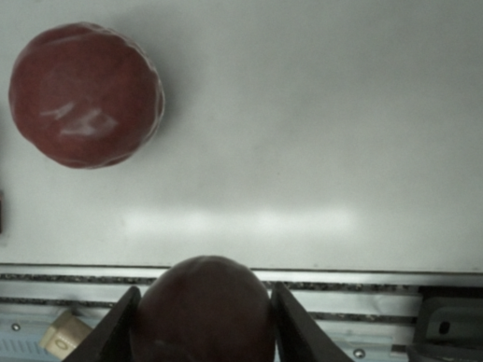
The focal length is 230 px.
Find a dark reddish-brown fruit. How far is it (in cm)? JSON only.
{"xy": [57, 105], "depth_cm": 10.5}
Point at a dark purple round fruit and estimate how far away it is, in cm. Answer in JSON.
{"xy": [189, 311], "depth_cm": 7.0}
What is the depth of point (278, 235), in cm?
18.2
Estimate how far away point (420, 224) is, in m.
0.16
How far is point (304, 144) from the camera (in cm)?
16.0
